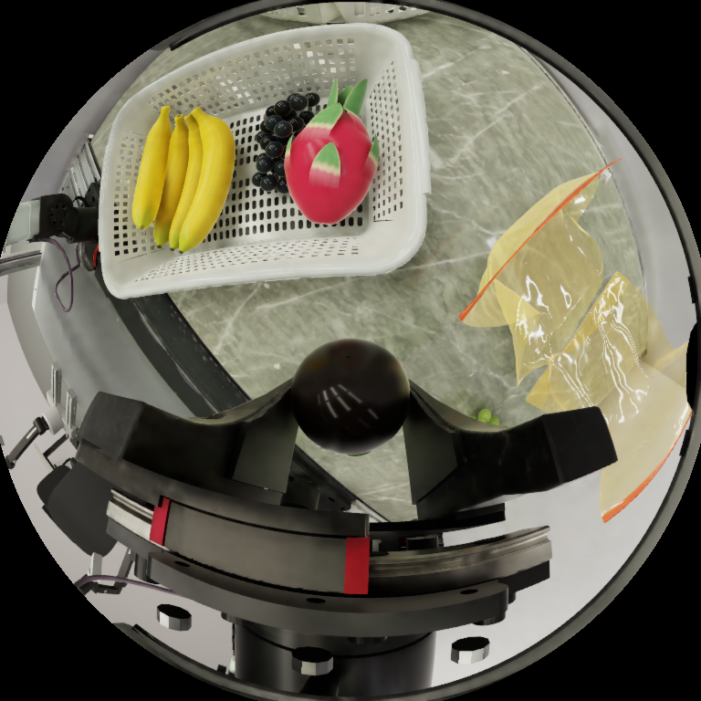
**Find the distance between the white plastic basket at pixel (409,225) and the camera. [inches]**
6.4 in.

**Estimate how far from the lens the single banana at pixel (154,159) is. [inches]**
6.6 in.

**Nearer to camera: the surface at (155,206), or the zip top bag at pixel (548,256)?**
The surface at (155,206).

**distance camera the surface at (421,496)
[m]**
0.092 m.

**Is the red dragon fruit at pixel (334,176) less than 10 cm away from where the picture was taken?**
No.

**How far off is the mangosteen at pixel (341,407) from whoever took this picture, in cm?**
9.9 cm.

